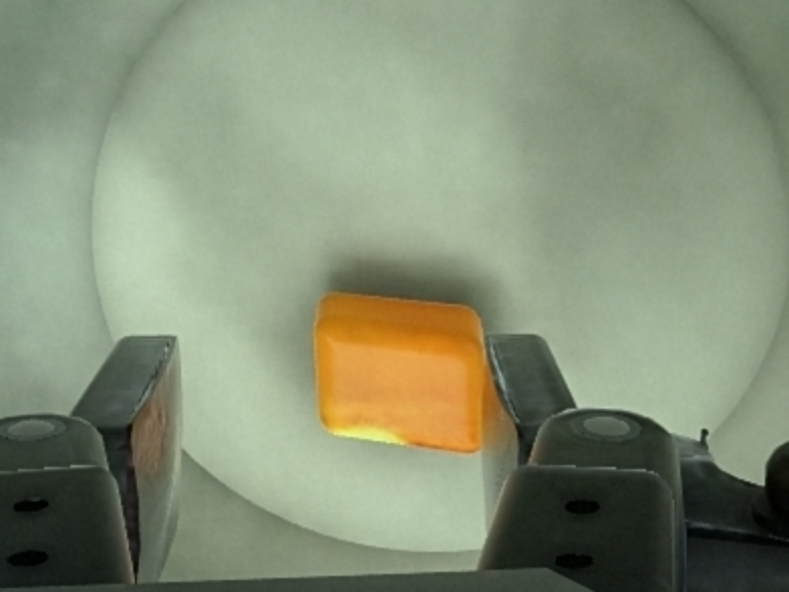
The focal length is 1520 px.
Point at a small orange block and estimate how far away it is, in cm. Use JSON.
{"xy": [369, 373], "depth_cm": 18.7}
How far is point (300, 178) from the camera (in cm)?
19.3
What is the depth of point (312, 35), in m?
0.19
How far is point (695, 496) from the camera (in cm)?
13.0
